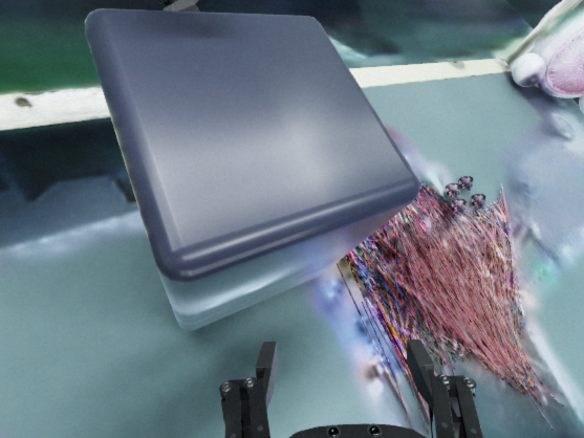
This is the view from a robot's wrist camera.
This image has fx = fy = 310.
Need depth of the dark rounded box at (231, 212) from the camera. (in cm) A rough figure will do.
Approximately 14 centimeters.
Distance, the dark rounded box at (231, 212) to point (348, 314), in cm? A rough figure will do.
Close to 24 centimeters.
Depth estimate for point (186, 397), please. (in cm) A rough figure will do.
Point (186, 397) sits about 26 centimeters away.
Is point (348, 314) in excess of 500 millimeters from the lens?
No.
